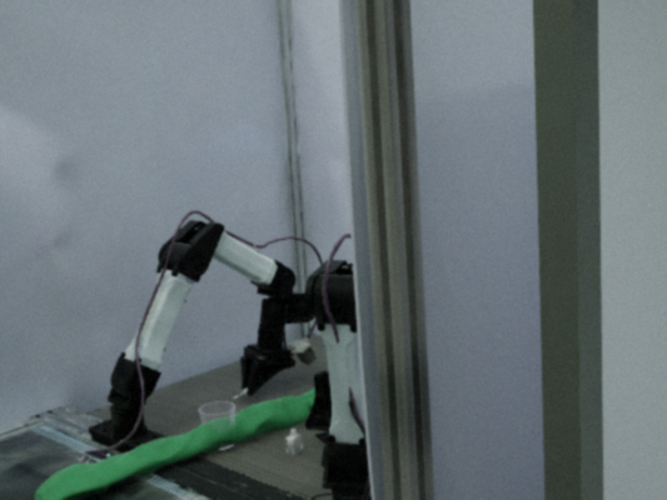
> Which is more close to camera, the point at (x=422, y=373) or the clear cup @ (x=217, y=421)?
point at (x=422, y=373)
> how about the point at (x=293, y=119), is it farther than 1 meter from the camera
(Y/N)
Y.
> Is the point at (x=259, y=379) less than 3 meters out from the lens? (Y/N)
Y.
